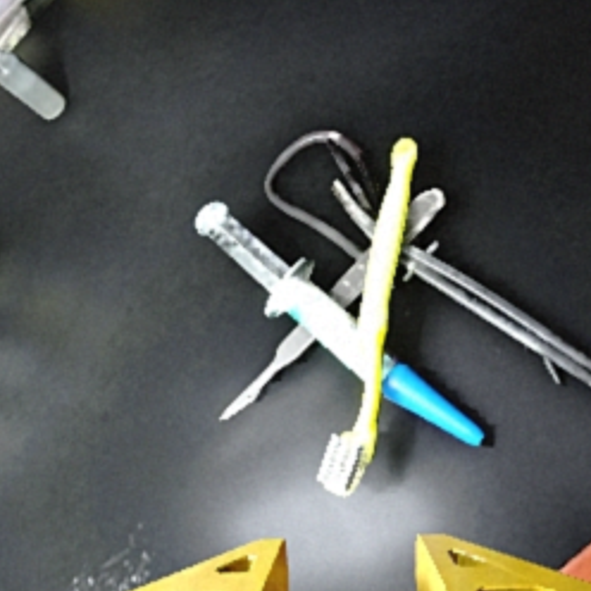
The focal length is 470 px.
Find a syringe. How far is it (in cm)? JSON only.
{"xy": [318, 303], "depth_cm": 19.6}
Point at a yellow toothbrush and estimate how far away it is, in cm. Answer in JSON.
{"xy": [353, 453], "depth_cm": 16.1}
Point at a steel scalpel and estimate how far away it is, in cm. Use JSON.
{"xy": [301, 344], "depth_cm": 21.2}
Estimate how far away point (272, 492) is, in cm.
20.4
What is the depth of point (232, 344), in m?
0.23
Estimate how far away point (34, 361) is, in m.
0.28
